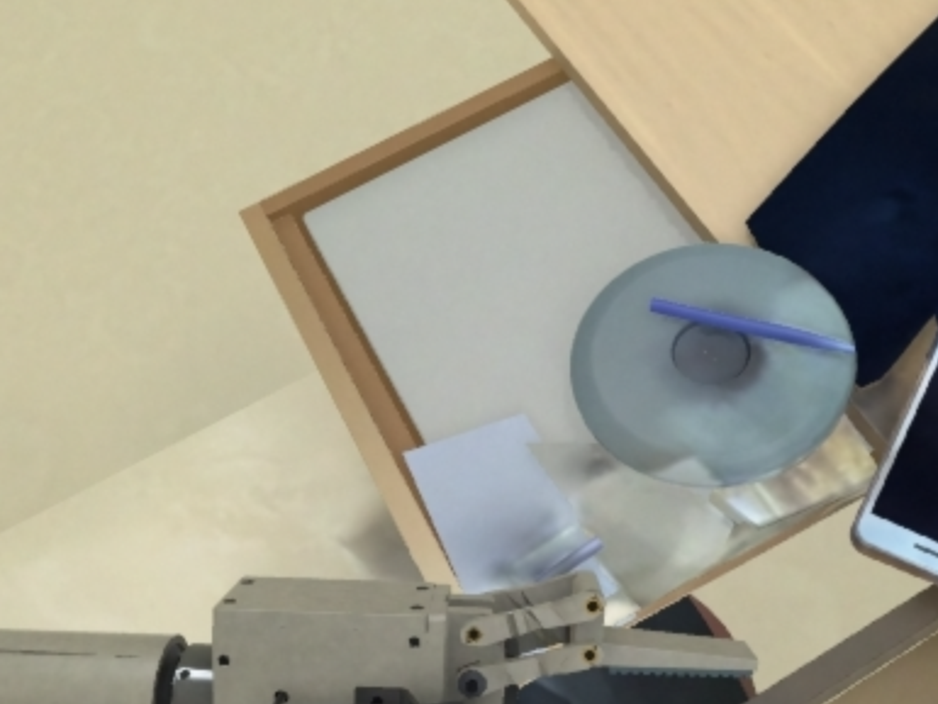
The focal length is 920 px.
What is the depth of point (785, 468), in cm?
52.8
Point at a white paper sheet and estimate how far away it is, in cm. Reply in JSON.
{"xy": [471, 503], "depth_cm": 57.3}
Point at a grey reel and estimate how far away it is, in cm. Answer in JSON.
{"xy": [780, 403], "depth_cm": 53.5}
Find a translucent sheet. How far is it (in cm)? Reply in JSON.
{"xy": [620, 500], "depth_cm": 55.7}
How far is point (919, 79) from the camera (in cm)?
61.6
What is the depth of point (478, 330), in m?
0.639
